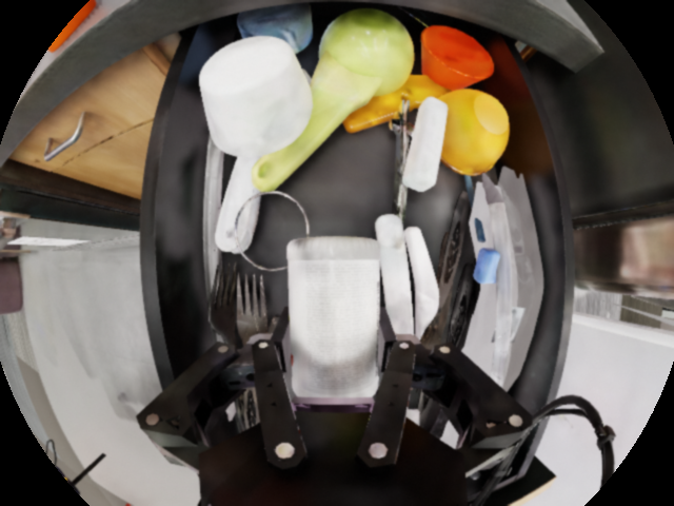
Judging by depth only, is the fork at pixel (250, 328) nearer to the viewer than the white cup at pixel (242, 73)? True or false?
False
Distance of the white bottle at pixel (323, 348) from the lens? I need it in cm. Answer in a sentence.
I'd say 11.1 centimetres.
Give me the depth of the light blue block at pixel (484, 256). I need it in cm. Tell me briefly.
Close to 13.7 centimetres.
